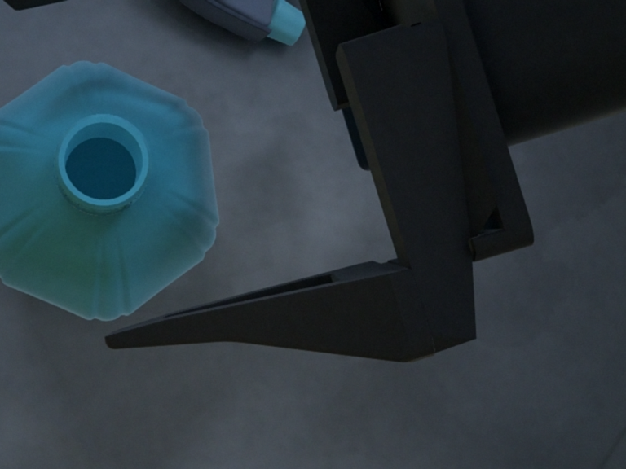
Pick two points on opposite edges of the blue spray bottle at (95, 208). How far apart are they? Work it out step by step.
Actual size ≈ 8.1 cm
Edges: (79, 61), (108, 320)
Size in pixels = sqrt((108 - 79)^2 + (320 - 61)^2) = 261 px
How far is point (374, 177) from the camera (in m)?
0.222
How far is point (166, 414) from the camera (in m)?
0.386
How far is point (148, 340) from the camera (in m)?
0.233
